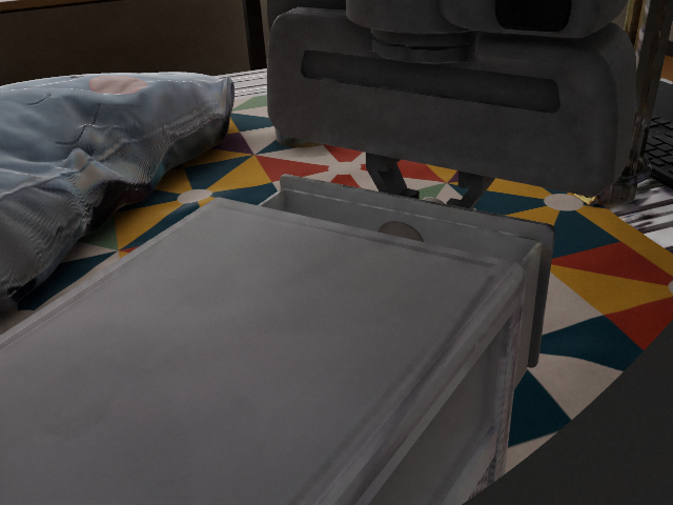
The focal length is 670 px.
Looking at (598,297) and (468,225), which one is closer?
(468,225)

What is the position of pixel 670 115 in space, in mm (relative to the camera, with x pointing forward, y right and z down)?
(954, 475, -195)

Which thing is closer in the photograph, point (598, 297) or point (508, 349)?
point (508, 349)

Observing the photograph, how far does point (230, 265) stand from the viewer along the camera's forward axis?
0.293 meters

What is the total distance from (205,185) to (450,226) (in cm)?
53.2

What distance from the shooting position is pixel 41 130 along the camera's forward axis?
727mm

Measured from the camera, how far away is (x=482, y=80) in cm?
32.2

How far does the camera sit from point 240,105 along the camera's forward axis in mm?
1084

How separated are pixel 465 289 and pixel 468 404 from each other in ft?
0.190

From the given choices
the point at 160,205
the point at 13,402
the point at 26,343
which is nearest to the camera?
the point at 13,402

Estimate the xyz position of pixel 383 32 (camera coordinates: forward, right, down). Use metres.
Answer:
(0.324, 0.023, -0.106)

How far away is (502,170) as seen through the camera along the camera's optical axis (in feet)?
1.099

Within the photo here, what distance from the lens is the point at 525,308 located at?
0.332 m

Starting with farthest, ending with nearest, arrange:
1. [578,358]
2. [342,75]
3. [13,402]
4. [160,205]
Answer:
[160,205] → [578,358] → [342,75] → [13,402]

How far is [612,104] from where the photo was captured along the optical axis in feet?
0.947

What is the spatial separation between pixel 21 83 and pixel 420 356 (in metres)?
0.757

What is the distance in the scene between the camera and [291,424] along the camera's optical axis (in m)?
0.210

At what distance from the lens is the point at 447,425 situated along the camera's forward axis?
276 millimetres

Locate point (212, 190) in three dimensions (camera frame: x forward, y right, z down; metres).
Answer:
(0.811, -0.149, -0.074)

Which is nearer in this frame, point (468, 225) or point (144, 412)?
point (144, 412)

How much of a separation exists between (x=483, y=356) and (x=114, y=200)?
55.2cm

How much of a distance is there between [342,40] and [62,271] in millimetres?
442
